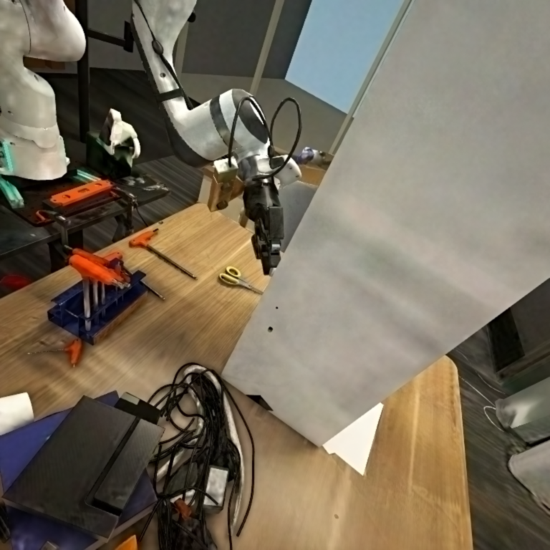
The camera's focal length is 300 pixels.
what depth is the orange slab at 95,192 at
(Unit: m) Answer in JSON. Answer: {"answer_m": 0.901}
what depth is point 346,532 at
(Unit: m) Answer in JSON. Answer: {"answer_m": 0.619}
what depth is the tangled black cables at 205,470 at
(Unit: m) Answer in JSON. Answer: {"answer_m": 0.574}
what depth is point 427,171 at
(Unit: m) Answer in JSON. Answer: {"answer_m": 0.353}
what depth is point 369,258 at
(Unit: m) Answer in JSON. Answer: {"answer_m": 0.436}
what depth is point 343,384 at
(Unit: m) Answer in JSON. Answer: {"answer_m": 0.584}
